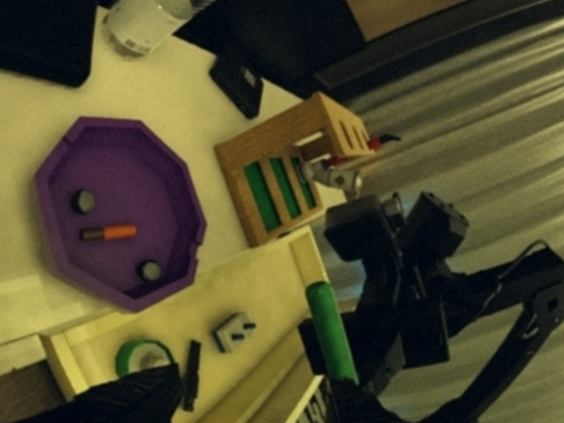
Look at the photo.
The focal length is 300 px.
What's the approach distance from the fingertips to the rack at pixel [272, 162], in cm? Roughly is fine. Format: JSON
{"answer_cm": 37}
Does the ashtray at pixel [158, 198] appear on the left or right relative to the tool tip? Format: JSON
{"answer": "left"}
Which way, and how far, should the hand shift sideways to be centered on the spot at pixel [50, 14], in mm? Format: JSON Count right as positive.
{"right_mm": -174}
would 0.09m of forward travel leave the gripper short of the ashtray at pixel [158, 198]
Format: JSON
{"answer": true}
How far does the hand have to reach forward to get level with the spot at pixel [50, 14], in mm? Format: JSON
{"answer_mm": 65}
